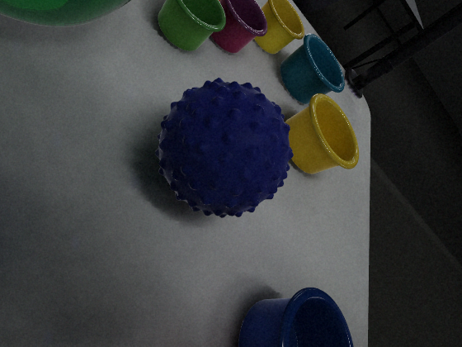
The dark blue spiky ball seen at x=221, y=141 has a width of 7.6cm.
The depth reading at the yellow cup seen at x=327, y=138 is 33.1cm.
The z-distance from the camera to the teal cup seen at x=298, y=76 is 32.9cm.
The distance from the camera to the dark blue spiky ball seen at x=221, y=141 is 13.5cm.
